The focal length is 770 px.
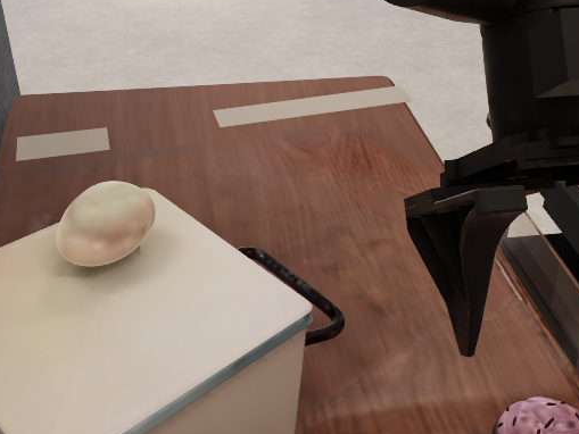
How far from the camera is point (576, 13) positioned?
10.48 inches

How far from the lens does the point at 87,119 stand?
0.731 meters

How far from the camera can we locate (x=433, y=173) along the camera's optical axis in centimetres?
66.3

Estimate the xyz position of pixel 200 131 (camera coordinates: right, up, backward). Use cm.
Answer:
(-8.3, 8.0, -71.7)

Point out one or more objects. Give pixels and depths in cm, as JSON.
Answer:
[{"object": "black handle", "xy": [321, 299], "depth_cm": 45.9}]

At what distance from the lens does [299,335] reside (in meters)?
0.377

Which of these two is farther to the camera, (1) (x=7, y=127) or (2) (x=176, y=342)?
(1) (x=7, y=127)

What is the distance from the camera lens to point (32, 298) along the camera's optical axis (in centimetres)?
36.9

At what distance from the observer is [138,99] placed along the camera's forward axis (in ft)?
2.519

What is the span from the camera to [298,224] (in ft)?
1.959

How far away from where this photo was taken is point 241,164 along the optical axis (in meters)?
0.669

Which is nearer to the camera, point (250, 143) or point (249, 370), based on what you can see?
point (249, 370)

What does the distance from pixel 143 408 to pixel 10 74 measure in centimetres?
60.3

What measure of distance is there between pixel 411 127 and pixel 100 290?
0.428m

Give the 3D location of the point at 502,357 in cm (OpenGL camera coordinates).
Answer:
(13.4, -8.9, -48.3)

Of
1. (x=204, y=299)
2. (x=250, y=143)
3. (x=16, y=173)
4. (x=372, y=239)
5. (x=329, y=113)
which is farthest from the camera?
(x=329, y=113)

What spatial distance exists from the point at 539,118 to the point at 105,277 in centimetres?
22.0

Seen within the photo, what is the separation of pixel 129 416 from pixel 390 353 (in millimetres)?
216
